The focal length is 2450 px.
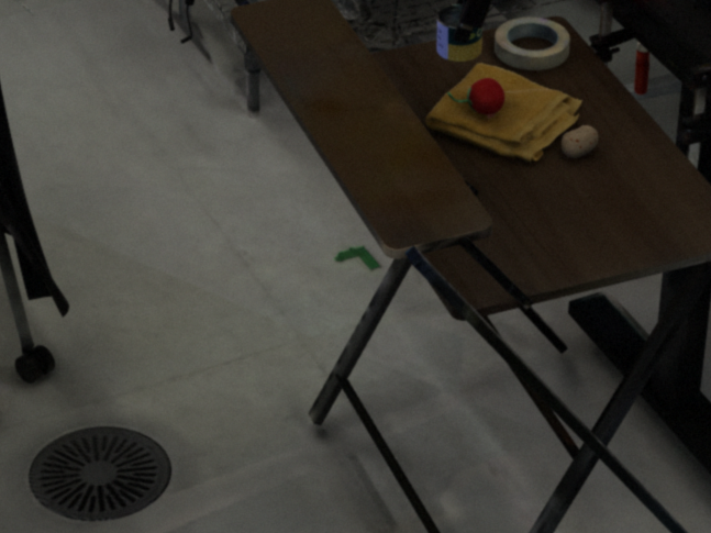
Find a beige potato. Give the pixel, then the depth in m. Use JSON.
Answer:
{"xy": [573, 142], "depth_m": 3.456}

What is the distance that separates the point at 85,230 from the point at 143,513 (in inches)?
31.02

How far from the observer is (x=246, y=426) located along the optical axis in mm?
4087

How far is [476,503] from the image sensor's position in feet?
12.915

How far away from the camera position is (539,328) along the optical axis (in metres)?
4.160

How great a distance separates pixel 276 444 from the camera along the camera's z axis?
405.2cm

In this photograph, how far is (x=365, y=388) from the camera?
416.8 cm

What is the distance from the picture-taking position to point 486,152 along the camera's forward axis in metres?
3.484

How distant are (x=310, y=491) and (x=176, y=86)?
124.6 centimetres

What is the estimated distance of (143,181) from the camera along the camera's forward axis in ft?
15.286

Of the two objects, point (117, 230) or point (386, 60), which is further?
point (117, 230)

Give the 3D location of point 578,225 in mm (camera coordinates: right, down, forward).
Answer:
(305, -56, 3345)

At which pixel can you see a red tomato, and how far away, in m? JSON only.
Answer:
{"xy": [479, 93], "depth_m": 3.488}

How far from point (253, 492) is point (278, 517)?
7.1cm

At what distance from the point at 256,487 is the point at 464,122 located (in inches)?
31.52

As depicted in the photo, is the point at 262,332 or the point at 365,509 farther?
the point at 262,332

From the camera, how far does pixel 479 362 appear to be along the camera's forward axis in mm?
4226

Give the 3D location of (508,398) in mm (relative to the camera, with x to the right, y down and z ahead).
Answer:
(259, 224, 4148)

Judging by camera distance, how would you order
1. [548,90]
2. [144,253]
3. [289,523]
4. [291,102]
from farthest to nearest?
[144,253] → [289,523] → [548,90] → [291,102]
